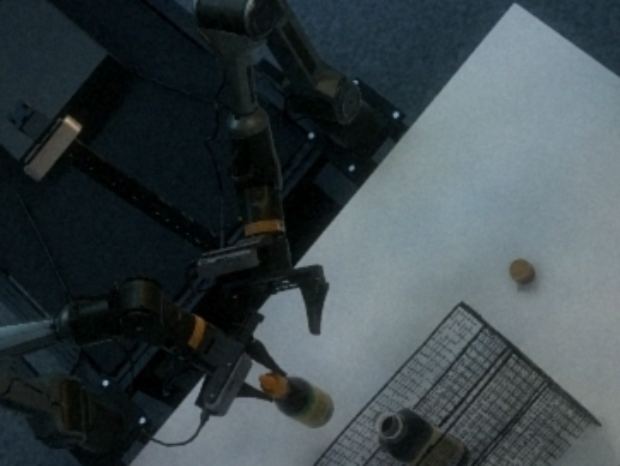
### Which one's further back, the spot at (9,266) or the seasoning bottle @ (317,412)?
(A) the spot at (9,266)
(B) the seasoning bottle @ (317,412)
A

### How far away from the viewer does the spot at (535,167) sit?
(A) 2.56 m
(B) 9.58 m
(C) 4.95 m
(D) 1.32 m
A

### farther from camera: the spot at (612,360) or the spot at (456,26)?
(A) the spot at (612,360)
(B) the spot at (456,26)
B

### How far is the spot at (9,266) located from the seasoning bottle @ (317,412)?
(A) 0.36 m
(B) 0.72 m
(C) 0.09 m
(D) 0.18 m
B

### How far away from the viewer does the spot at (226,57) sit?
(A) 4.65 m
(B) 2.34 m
B

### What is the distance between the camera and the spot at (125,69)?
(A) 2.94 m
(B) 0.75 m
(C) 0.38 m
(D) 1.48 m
A

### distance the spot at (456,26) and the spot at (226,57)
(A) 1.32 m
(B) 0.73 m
A

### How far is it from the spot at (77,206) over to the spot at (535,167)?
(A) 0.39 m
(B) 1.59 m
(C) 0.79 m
C

